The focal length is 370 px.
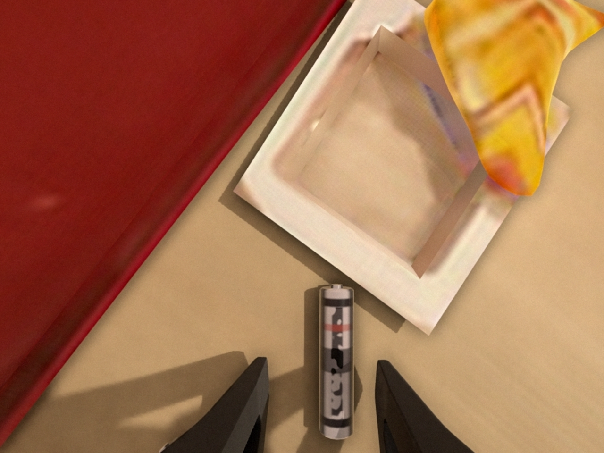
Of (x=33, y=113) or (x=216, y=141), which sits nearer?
(x=33, y=113)

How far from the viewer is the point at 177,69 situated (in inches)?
3.47

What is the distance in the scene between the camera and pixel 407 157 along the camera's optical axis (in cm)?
11.7

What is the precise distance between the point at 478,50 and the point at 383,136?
0.034 meters

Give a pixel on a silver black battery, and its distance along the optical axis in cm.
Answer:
[339, 300], 10.7 cm

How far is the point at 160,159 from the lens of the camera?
10.4 cm

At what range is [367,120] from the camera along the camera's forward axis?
0.118 metres

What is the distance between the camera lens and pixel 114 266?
0.113m

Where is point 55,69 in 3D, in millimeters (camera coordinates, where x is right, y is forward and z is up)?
(-44, 65, 28)

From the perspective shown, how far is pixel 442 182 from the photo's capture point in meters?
0.116

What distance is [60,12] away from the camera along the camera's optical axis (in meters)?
0.060

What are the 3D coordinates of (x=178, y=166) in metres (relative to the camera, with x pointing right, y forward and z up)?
(-0.038, 0.111, 0.018)

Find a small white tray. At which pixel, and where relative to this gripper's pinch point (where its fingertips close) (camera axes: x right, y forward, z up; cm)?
[457,147], offset (4.3, 0.9, 6.8)

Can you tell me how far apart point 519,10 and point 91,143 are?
0.356ft

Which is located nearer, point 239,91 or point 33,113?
point 33,113

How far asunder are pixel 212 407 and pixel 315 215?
5.7 cm

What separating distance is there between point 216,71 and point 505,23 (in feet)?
0.247

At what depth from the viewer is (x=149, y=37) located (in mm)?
77

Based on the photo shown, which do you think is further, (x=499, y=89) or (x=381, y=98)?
(x=381, y=98)
